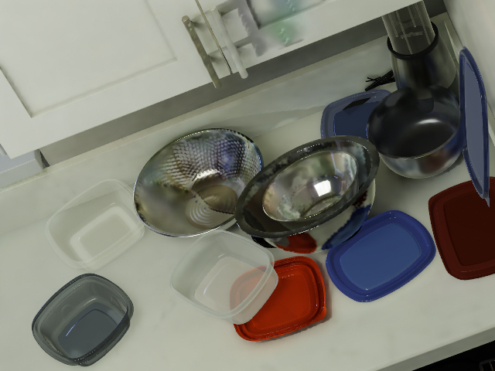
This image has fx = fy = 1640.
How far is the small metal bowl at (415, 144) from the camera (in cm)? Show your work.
Actual size ≈ 17.8 cm
Edges: (366, 133), (463, 129)
Size in pixels = √((463 - 366)² + (133 - 129)²) = 97 px
Distance from the camera = focal length · actual size / size in pixels = 1640 · 17.8 / 97 = 300.9 cm
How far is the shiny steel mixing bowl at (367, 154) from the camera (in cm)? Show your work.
Actual size ≈ 26.6 cm
Edges: (244, 232), (378, 165)
Size in pixels = √((378 - 244)² + (232 - 165)²) = 150 px
Distance from the camera = focal length · actual size / size in pixels = 1640 · 26.6 / 150 = 290.8 cm
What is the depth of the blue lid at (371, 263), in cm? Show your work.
Actual size ≈ 19.1 cm
Edges: (339, 289), (421, 224)
Size in pixels = √((421 - 339)² + (289 - 224)²) = 105 px
Distance from the camera = focal length · actual size / size in pixels = 1640 · 19.1 / 105 = 298.3 cm
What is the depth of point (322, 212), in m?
2.897
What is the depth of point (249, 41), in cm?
264.1
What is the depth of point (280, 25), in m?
2.629
